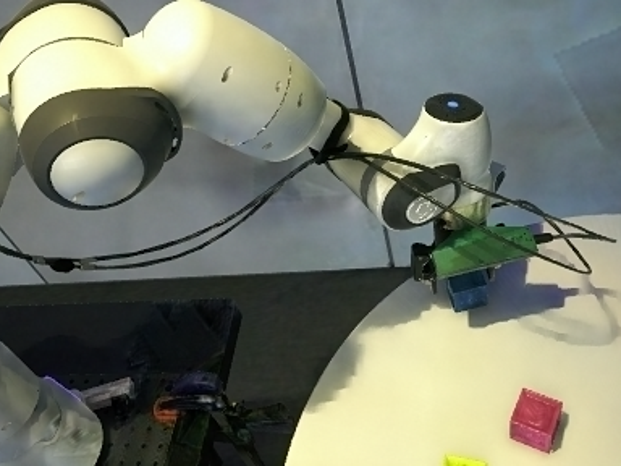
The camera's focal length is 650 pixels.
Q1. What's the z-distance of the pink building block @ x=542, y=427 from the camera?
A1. 32.7 inches

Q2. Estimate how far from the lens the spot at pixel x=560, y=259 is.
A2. 41.6 inches

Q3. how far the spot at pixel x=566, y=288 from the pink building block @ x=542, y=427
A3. 10.6 inches

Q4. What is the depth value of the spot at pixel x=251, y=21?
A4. 57.4 inches

